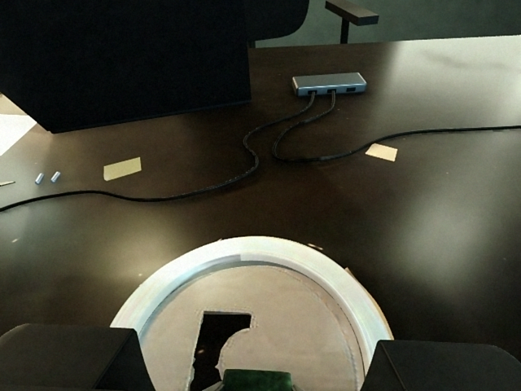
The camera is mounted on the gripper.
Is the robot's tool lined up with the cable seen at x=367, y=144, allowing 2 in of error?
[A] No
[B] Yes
[A] No

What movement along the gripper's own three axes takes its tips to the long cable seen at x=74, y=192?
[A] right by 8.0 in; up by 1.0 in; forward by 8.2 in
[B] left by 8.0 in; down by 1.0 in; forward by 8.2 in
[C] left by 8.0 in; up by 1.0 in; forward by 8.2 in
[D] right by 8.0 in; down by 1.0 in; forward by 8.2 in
[C] left by 8.0 in; up by 1.0 in; forward by 8.2 in

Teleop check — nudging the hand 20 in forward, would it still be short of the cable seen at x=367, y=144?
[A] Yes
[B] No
[B] No

